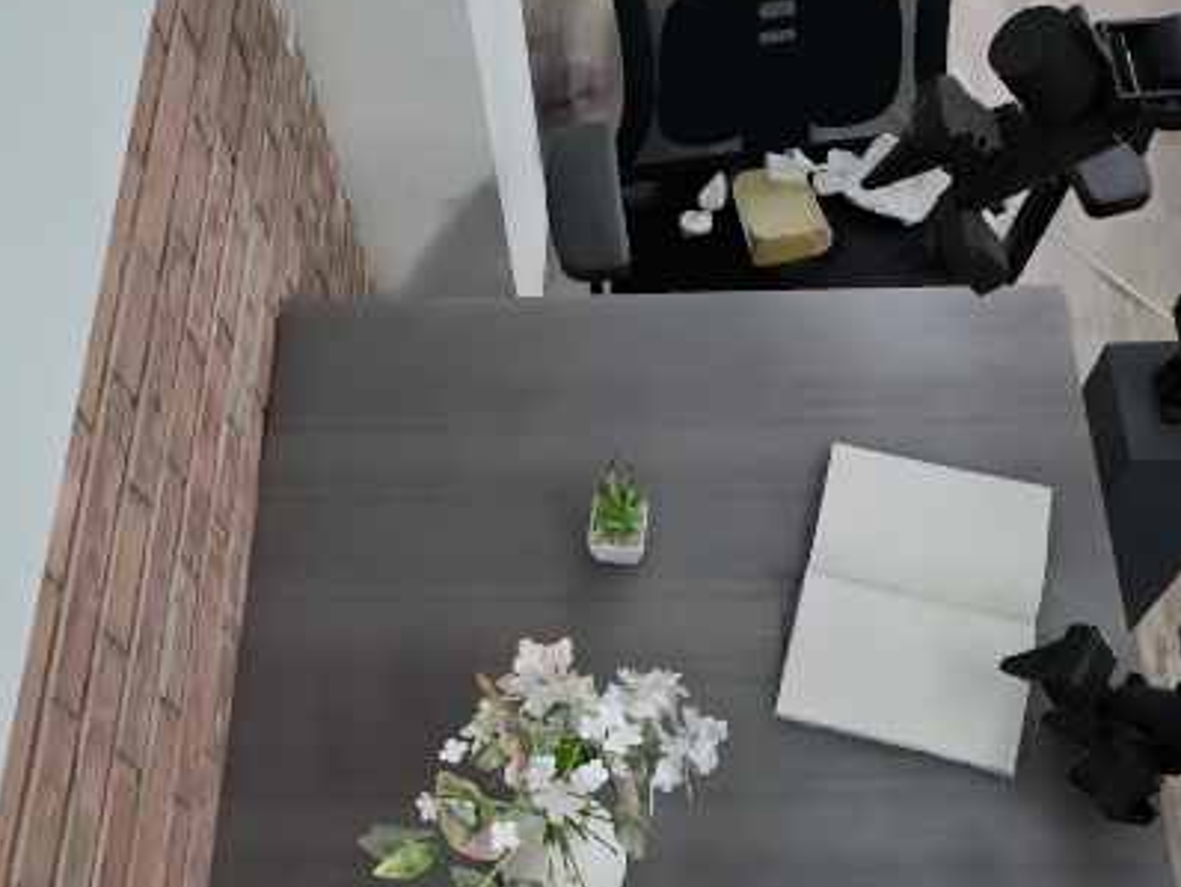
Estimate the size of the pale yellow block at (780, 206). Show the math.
Physical span: about 13.0 cm
Edges: (770, 169), (795, 257)
Span in the image = sqrt((795 - 770)^2 + (257 - 169)^2) = 91 px
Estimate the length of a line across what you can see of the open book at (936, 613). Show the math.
Physical span: about 21.5 cm
Edges: (801, 586), (1035, 633)
Span in the image = sqrt((1035 - 801)^2 + (633 - 586)^2) = 239 px
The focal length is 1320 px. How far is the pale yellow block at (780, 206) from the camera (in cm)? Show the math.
Depth = focal length * physical span / span in the image = 1320 * 13.0 / 91 = 188.6 cm
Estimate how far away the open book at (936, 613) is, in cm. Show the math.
Depth = focal length * physical span / span in the image = 1320 * 21.5 / 239 = 118.7 cm
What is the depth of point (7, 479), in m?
0.509
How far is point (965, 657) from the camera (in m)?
1.187
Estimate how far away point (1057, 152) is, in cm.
97.7
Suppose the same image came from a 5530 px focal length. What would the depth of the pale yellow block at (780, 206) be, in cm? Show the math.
Depth = focal length * physical span / span in the image = 5530 * 13.0 / 91 = 790.0 cm
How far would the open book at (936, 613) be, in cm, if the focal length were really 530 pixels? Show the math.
Depth = focal length * physical span / span in the image = 530 * 21.5 / 239 = 47.7 cm
